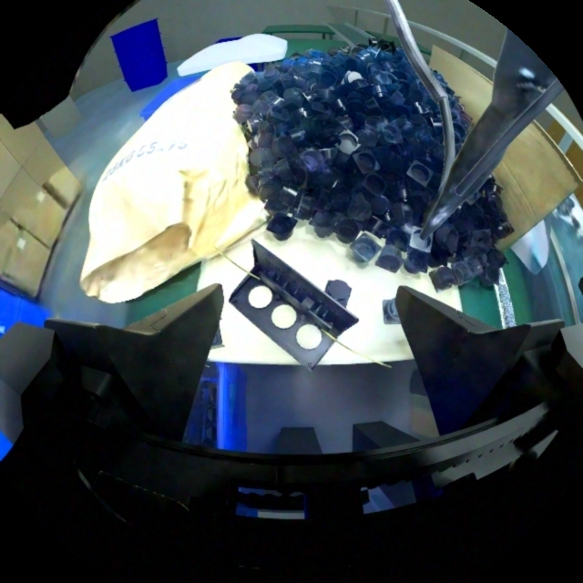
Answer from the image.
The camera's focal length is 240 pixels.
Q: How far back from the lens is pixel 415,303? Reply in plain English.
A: Pixel 415,303 sits about 91 millimetres away.
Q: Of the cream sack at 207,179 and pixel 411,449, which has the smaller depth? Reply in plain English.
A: Pixel 411,449 is closer to the camera.
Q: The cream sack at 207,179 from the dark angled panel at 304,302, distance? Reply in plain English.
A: 229 millimetres or so.
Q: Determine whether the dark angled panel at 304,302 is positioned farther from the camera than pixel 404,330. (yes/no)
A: Yes
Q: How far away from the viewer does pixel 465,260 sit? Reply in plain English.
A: Close to 372 millimetres.
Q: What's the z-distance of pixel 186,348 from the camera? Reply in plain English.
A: Roughly 76 millimetres.
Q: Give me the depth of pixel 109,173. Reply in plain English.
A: I'd say 301 millimetres.
